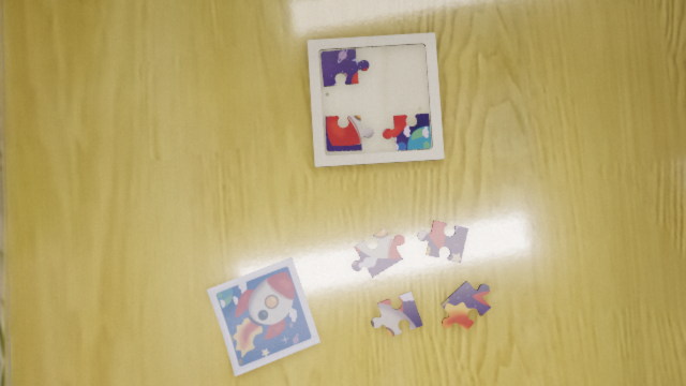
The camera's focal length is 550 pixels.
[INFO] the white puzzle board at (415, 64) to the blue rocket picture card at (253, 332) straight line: 10.5 in
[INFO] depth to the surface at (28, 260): 18.2 in
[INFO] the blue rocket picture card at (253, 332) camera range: 18.1 in
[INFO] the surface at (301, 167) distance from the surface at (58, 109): 8.5 in
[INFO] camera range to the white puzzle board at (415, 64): 18.6 in
